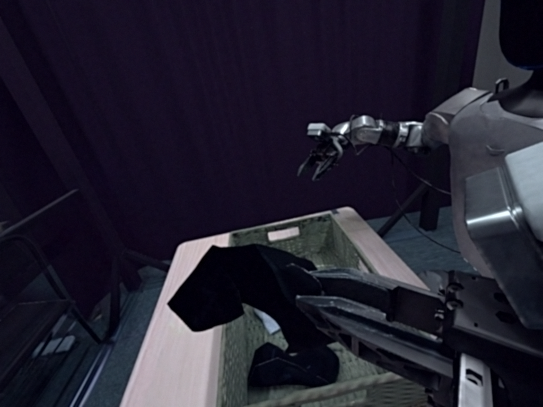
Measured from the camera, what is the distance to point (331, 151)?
1.985 feet

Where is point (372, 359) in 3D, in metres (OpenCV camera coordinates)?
(0.049, 0.075, 0.118)

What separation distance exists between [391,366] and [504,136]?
337mm

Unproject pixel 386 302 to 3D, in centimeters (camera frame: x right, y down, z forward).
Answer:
(6.3, 5.4, 13.4)

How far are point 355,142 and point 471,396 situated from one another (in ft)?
2.082

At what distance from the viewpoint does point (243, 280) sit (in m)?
0.190

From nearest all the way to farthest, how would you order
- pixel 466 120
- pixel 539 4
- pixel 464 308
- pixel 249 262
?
pixel 464 308
pixel 249 262
pixel 539 4
pixel 466 120

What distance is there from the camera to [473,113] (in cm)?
35.1

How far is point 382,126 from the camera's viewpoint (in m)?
0.613

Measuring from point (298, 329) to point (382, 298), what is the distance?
0.390 ft

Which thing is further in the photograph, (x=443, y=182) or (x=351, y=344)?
(x=443, y=182)

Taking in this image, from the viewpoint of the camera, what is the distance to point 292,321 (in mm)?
222

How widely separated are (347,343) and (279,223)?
475 millimetres

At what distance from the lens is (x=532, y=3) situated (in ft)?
0.811

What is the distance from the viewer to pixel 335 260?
0.616 metres

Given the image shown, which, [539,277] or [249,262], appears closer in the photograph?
[539,277]

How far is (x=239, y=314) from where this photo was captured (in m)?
0.205
